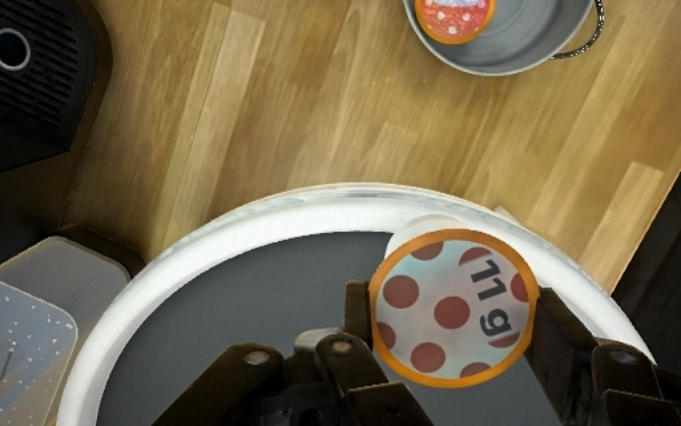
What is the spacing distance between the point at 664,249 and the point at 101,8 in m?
1.224

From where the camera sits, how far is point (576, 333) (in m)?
0.134

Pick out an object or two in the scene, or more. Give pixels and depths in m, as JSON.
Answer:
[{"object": "coffee pod", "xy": [430, 329], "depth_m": 0.158}]

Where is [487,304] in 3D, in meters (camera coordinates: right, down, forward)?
(0.042, 0.026, 0.155)

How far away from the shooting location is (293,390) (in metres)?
0.114

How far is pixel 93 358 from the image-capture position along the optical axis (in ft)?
0.799

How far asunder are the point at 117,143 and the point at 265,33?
14.6 centimetres

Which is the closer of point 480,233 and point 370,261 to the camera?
point 480,233

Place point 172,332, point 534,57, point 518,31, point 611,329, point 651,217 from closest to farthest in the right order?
point 611,329
point 172,332
point 534,57
point 518,31
point 651,217

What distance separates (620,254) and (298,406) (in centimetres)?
39.7

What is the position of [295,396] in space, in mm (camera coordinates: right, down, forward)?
(-9, 39, 114)

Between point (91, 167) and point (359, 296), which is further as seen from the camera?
point (91, 167)

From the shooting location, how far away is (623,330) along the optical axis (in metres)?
0.230

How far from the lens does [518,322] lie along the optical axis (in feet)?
0.515

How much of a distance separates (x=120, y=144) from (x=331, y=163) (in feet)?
0.551

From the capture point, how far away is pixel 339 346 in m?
0.121

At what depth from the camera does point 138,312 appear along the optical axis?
23.8 cm

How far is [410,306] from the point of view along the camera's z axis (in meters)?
0.156
